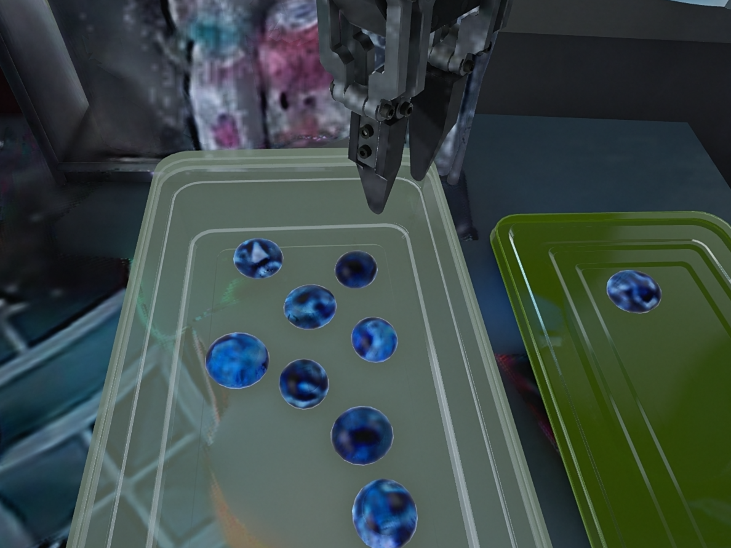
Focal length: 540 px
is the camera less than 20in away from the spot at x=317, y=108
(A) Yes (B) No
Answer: (A) Yes
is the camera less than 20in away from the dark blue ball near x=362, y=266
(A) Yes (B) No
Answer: (A) Yes
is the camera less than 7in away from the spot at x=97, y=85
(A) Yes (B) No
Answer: (B) No
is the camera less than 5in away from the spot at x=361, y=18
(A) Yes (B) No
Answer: (B) No
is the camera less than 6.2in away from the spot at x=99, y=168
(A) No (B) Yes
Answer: (A) No
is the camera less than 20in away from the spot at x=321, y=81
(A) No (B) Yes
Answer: (B) Yes
